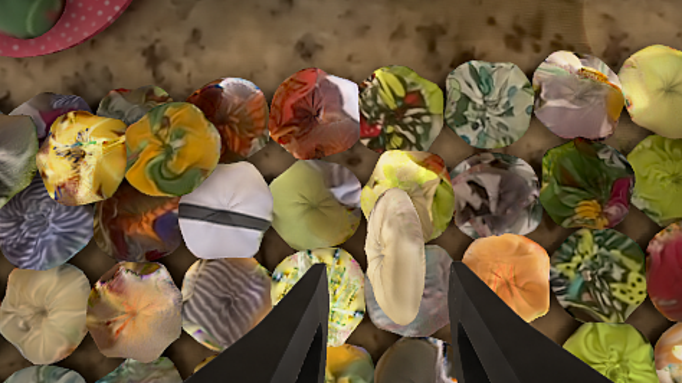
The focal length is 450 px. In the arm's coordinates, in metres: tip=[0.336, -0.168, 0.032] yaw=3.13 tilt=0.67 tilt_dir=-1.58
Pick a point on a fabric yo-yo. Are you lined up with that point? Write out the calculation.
Fabric yo-yo: pixel (399, 233)
Where the gripper would land if it went straight down: (387, 273)
Offset right in the picture ~ 0.004 m
Offset up in the picture ~ 0.012 m
Picture right, in the arm's axes = (cos(yaw), sin(yaw)) = (cos(3.13), sin(3.13)) = (-1.000, 0.012)
Picture up, in the arm's axes = (-sin(yaw), cos(yaw)) = (-0.012, -1.000)
Move = offset right * picture right + offset up * picture up = 0.004 * (-1.000, 0.012) + 0.012 * (-0.012, -1.000) = (-0.004, -0.012) m
Goal = tip + move = (0.336, -0.168) + (-0.004, -0.012) = (0.332, -0.180) m
Distance to move = sqrt((-0.004)**2 + (-0.012)**2) = 0.013 m
Lined up (within 0.02 m)? 0.013 < 0.02, so yes
